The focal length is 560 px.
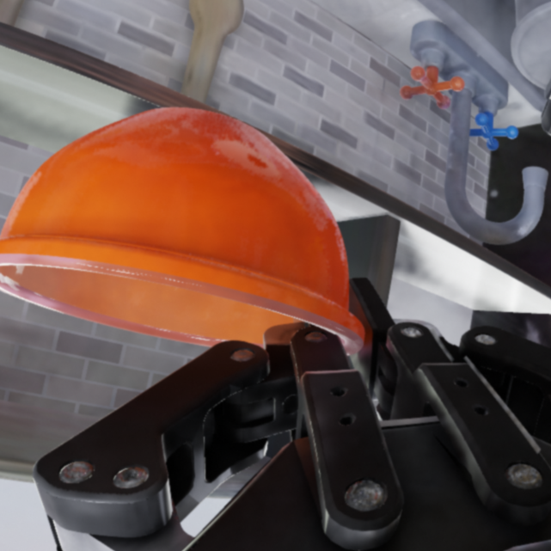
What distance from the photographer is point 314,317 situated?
11.3 centimetres

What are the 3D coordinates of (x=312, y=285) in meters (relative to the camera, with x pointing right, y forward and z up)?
(0.008, 0.121, -0.002)

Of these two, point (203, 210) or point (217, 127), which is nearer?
point (203, 210)

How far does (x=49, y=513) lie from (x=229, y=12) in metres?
0.377

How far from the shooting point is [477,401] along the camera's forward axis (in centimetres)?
9.3

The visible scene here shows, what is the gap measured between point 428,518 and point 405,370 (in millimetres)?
46

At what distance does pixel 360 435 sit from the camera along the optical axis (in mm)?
84

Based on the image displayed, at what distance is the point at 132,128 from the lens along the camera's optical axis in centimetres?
12.3

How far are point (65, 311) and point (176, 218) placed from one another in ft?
0.304

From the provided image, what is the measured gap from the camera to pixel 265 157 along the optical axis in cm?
12.7

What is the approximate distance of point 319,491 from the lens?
3.02 inches

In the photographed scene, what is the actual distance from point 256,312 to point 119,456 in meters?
0.112

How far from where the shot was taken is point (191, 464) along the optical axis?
0.338 feet

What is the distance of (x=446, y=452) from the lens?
0.089 meters

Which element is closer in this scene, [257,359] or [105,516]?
[105,516]

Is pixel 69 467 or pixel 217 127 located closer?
pixel 69 467

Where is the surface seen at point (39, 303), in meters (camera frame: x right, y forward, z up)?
(-0.078, 0.171, -0.009)
